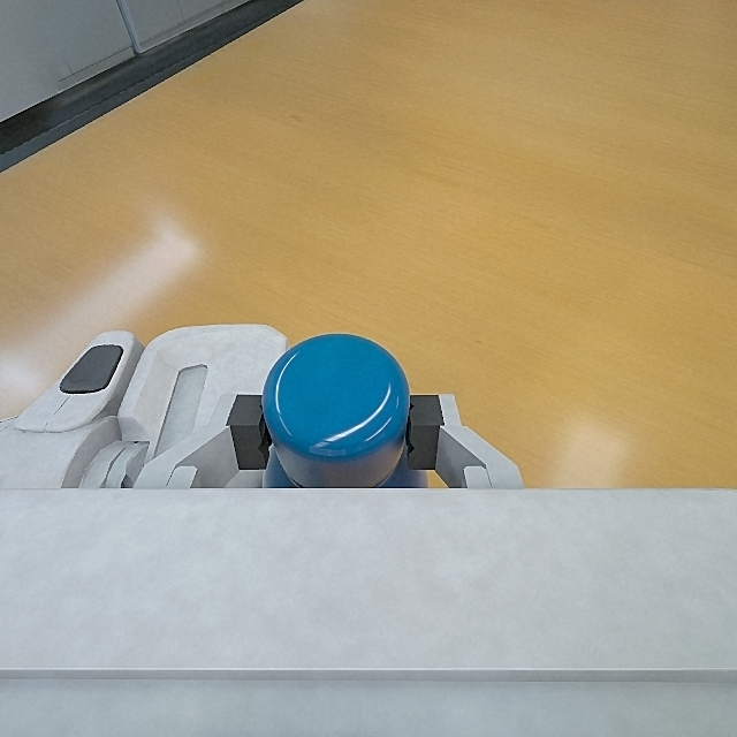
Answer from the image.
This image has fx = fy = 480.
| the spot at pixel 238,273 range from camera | 51.9 cm |
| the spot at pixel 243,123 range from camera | 69.6 cm |
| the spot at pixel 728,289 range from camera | 49.3 cm |
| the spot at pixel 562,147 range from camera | 64.4 cm |
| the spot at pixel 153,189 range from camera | 60.8 cm |
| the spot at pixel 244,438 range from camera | 13.8 cm |
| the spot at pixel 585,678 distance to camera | 7.5 cm |
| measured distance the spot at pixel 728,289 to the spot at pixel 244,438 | 54.9 cm |
